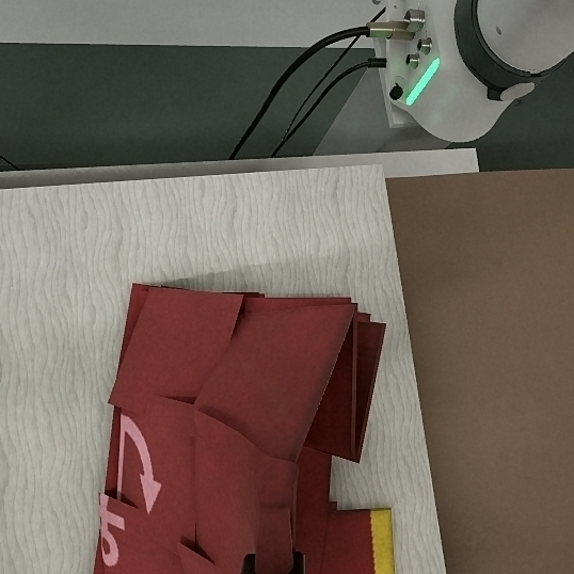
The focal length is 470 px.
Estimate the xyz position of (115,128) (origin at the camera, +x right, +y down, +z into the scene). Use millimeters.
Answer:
(-425, -394, 1182)

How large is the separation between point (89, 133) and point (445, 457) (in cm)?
110.2

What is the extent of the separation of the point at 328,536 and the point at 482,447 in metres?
0.225

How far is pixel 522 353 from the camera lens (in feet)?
1.601

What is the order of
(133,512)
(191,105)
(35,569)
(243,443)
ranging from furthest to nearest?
(191,105) > (35,569) > (133,512) > (243,443)

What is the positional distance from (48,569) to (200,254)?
0.725ft

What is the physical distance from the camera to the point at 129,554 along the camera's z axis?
27.4cm

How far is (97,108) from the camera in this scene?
3.870ft

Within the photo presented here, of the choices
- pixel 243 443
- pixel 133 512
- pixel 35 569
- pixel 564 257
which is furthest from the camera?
pixel 564 257

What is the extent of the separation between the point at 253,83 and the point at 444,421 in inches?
42.32

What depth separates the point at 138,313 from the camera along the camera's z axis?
31.4 centimetres

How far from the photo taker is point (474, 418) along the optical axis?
0.470 m

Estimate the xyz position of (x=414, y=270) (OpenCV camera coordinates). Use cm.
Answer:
(13.1, -1.7, 47.6)

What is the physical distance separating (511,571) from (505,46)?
51.9cm

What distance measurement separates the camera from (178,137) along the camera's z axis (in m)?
1.209

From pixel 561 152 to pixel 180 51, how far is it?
45.25 inches

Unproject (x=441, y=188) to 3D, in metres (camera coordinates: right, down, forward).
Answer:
(0.163, -0.104, 0.491)

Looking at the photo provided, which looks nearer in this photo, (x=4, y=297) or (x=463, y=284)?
(x=4, y=297)

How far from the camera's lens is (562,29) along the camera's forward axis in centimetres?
40.8

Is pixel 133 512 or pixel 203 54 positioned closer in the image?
pixel 133 512

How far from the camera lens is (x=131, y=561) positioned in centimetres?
27.4

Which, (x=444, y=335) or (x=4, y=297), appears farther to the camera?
(x=444, y=335)

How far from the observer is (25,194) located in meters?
0.315
